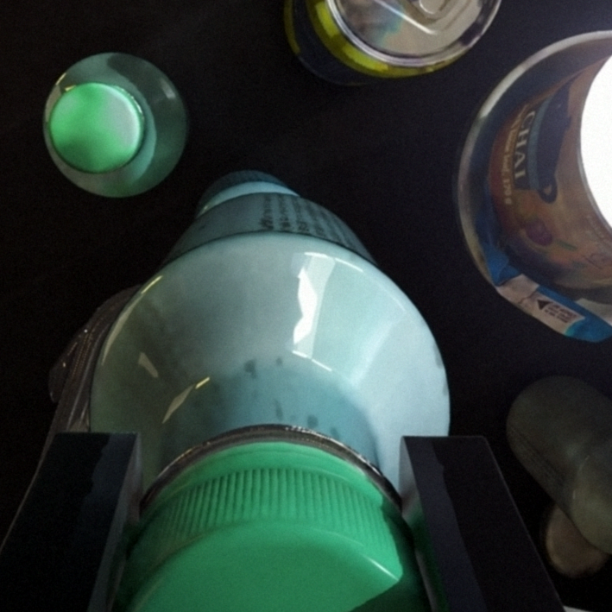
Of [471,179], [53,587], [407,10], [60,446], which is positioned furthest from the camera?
[471,179]

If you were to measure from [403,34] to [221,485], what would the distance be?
0.26m

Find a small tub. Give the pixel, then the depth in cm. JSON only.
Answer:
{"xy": [566, 212], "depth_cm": 38.0}

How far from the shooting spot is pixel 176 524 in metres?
0.08

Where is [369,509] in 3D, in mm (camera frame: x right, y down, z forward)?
(5, 15, 81)

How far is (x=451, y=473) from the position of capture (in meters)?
0.09

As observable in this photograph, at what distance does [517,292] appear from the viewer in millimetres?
393

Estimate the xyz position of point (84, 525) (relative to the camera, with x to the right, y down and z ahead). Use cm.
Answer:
(-1.6, 1.6, 7.7)

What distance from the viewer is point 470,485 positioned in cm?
8.4

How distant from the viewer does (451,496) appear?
0.08 meters

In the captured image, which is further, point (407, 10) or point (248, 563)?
point (407, 10)

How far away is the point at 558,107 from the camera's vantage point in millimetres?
384

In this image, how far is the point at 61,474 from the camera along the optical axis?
0.08 m

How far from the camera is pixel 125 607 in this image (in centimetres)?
7.3

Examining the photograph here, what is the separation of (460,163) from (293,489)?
33.6 centimetres

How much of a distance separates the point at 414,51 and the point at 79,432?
249 millimetres

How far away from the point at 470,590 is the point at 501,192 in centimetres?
35.5

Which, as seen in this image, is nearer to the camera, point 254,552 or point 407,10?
point 254,552

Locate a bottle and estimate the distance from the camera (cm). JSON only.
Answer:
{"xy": [590, 477], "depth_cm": 39.1}
